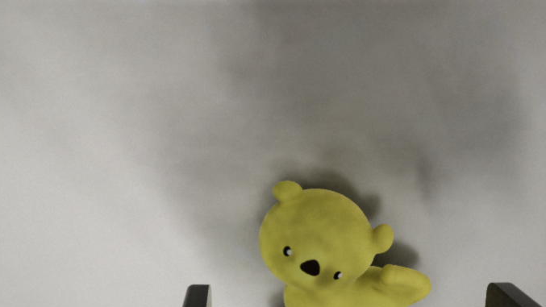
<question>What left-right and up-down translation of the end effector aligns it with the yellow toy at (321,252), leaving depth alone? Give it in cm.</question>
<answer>Go 0.2 cm left and 0.5 cm up.</answer>
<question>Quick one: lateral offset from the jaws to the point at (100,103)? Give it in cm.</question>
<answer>9.2 cm left.</answer>
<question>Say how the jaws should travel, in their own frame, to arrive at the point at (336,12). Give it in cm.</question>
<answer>Go 0.3 cm right, 9.5 cm up and 4.3 cm forward.</answer>
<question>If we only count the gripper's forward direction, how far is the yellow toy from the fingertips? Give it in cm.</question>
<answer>That'd be 2.5 cm.</answer>
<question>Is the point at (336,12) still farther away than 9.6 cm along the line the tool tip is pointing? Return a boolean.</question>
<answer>False</answer>
